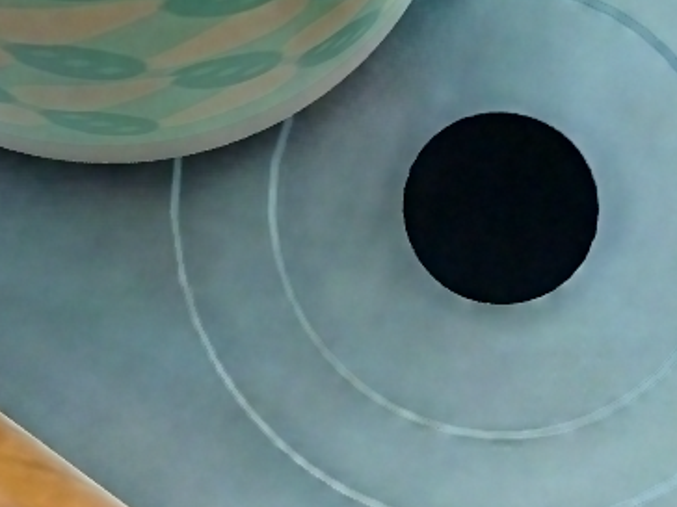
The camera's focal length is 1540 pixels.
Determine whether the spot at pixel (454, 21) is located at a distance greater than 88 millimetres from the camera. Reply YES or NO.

YES.

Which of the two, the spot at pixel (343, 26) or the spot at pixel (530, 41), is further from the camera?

spot at pixel (530, 41)

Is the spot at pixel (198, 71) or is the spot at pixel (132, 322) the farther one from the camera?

spot at pixel (132, 322)

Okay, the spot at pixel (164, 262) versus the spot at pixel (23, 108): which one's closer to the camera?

spot at pixel (23, 108)

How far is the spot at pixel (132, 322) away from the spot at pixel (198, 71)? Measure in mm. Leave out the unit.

35

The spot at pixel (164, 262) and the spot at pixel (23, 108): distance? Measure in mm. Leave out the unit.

26

